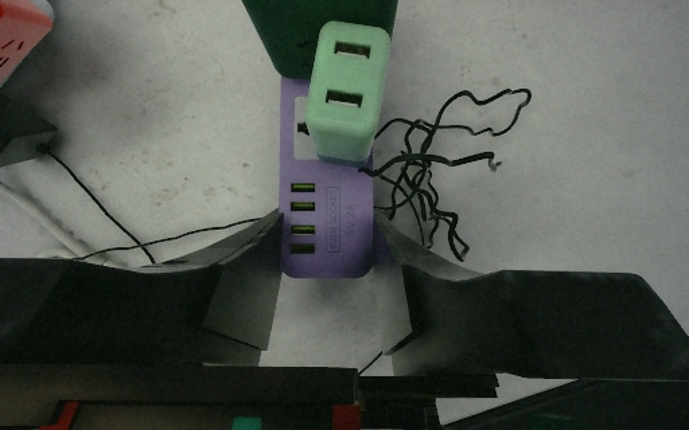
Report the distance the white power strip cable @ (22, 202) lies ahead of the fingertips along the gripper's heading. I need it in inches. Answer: 1.1 inches
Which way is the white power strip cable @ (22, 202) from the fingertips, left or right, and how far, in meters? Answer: 0.227 meters left
